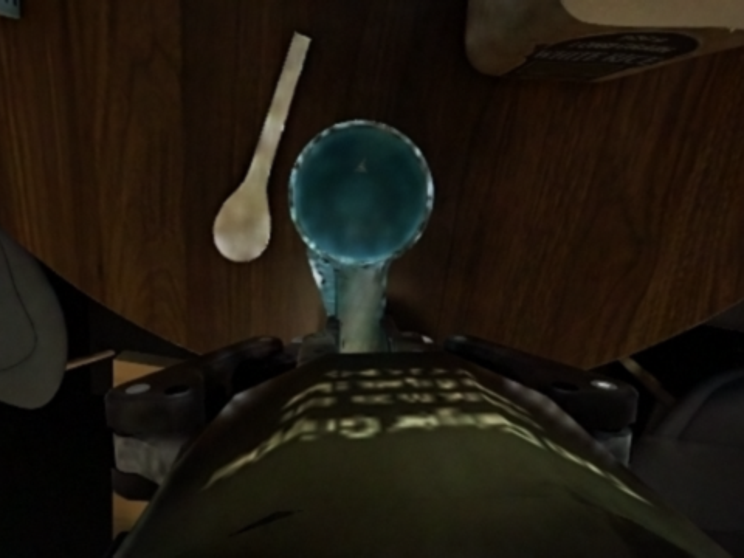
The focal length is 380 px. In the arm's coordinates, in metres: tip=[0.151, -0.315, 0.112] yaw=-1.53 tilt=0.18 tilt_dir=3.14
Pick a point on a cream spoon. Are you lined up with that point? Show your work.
Cream spoon: pixel (245, 210)
Where the gripper would land: (357, 300)
Error right in the picture ≈ -0.076 m
Error up in the picture ≈ 0.048 m
Picture right, in the arm's axes = (cos(yaw), sin(yaw)) = (cos(-1.53), sin(-1.53)) = (0.041, -0.999)
Picture up, in the arm's axes = (-sin(yaw), cos(yaw)) = (0.999, 0.041)
Move = error right * picture right + error up * picture up = -0.076 * (0.041, -0.999) + 0.048 * (0.999, 0.041) = (0.045, 0.078) m
Target = tip + move = (0.151, -0.315) + (0.045, 0.078) = (0.196, -0.237) m
Length of the move = sqrt(0.045^2 + 0.078^2) = 0.090 m
Lined up (within 0.02 m)? 0.090 >= 0.02, so no
